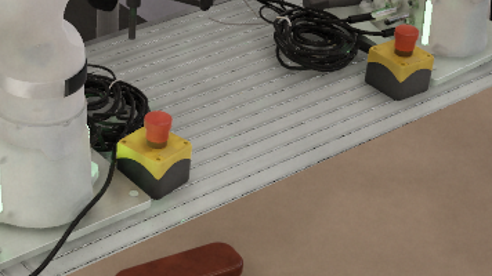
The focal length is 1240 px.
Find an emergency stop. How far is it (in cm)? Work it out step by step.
Pixel: (147, 146)
Endpoints: (134, 132), (185, 183)
Apparent span = √((185 - 134)² + (183 - 132)²) = 72 px
Real span ≈ 9.8 cm
Distance from the camera = focal length · real span / apparent span = 1240 · 9.8 / 72 = 168.8 cm
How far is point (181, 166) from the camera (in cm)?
167.6
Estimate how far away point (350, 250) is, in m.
1.37
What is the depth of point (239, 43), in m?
2.07
